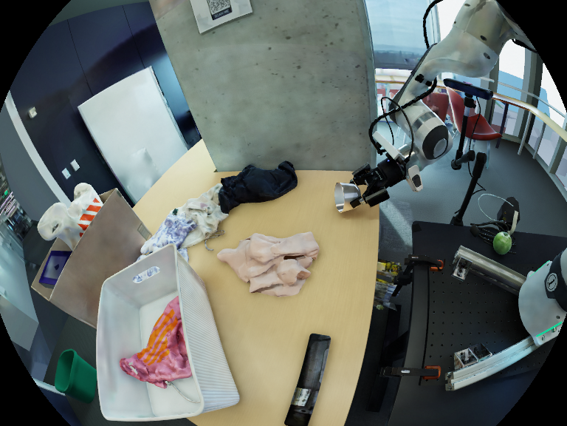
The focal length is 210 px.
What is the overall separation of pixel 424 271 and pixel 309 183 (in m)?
0.494

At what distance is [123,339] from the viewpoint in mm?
366

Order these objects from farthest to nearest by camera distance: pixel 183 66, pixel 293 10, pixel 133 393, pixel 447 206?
pixel 447 206, pixel 183 66, pixel 293 10, pixel 133 393

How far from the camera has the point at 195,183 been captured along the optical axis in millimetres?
984

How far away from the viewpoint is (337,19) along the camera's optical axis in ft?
1.276

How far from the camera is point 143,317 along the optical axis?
1.593 feet

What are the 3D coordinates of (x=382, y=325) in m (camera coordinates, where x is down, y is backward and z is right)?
(0.623, -0.939, 0.550)

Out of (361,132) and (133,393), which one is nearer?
(133,393)

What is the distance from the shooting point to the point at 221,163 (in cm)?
95.8

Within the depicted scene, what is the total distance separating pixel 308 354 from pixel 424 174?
78.91 inches

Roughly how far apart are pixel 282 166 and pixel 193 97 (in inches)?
19.15

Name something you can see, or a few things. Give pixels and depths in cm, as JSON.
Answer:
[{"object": "shiny metal cup", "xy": [342, 201], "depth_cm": 60.7}, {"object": "black clothing", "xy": [272, 187], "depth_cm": 74.9}, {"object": "white storage box", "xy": [125, 330], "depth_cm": 39.1}, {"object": "long black box", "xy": [306, 400], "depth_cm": 27.0}]

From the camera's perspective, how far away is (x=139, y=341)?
420mm

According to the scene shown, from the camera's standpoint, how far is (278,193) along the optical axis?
74.7cm

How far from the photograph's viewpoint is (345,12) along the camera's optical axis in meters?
0.365

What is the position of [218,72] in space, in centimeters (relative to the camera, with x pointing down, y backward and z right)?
(-51.4, -61.5, -24.0)

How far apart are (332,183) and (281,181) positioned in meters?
0.189

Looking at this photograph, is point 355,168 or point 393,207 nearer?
point 355,168
